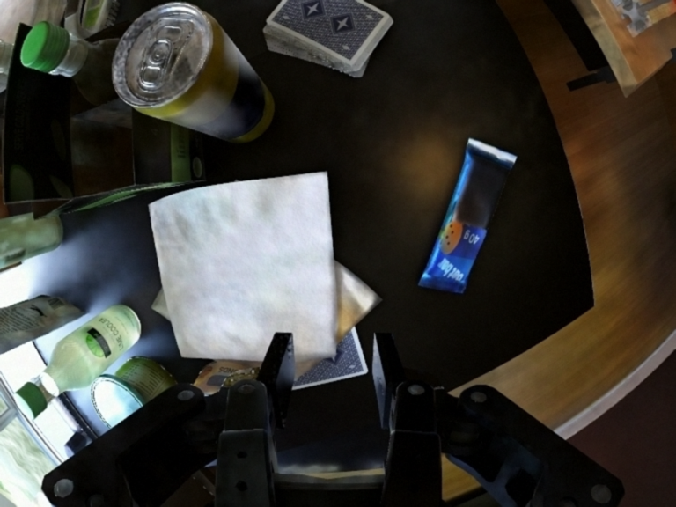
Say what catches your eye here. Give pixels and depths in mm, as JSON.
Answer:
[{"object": "white napkin", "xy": [230, 306], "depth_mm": 280}, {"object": "playing card", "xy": [339, 367], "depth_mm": 300}, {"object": "blue snack packet", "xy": [454, 247], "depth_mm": 260}, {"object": "green capped bottle", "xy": [106, 328], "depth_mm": 237}]

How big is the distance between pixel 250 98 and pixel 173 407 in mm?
169

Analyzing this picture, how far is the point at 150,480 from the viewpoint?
0.064 meters

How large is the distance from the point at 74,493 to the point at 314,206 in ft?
0.799

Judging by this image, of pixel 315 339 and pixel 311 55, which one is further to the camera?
pixel 315 339

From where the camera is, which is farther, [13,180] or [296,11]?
[296,11]

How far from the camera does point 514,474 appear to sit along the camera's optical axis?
6.3 cm

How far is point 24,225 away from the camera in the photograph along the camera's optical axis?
0.669ft

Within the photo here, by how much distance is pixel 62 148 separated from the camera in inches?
5.33

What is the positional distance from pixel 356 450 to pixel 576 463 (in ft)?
2.467

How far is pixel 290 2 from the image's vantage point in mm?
211

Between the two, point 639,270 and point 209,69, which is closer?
point 209,69

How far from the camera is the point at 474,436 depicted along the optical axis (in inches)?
3.15

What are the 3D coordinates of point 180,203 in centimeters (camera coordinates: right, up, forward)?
(-14.3, 4.5, 25.9)

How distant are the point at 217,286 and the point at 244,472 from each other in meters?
0.241

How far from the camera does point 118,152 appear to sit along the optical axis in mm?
197

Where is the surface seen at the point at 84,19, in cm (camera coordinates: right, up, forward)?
(-26.5, 24.4, 18.7)

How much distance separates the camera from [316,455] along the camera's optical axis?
26.35 inches
